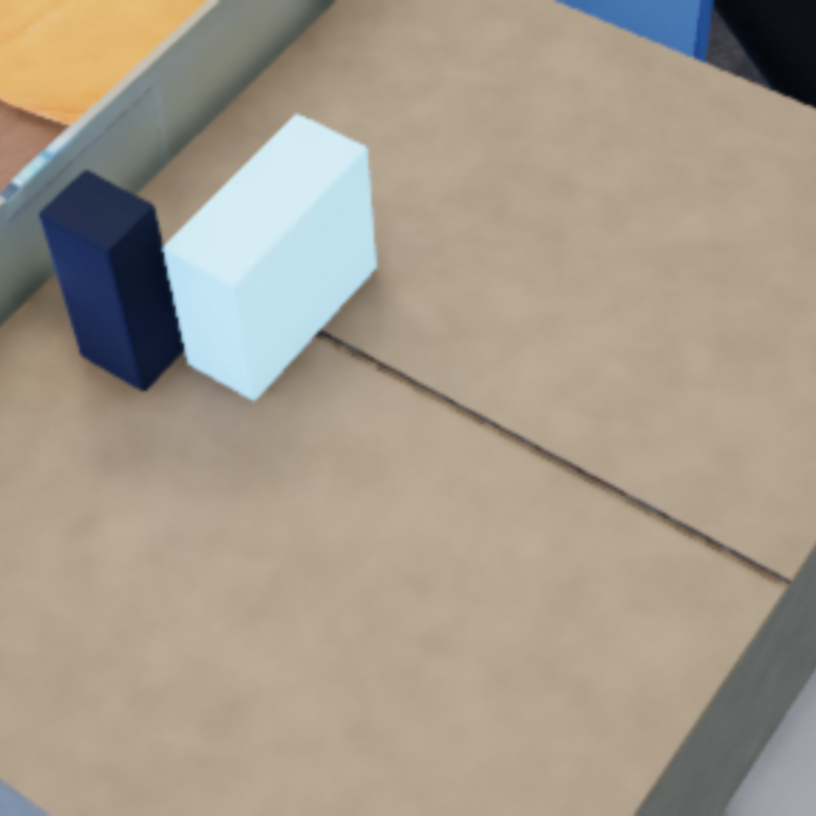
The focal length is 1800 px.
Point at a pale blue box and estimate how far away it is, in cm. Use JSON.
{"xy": [307, 236], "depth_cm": 77.9}
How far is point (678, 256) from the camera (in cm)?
84.2
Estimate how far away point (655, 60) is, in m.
0.92
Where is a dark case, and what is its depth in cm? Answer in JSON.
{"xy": [97, 262], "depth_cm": 75.2}
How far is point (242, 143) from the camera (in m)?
0.91
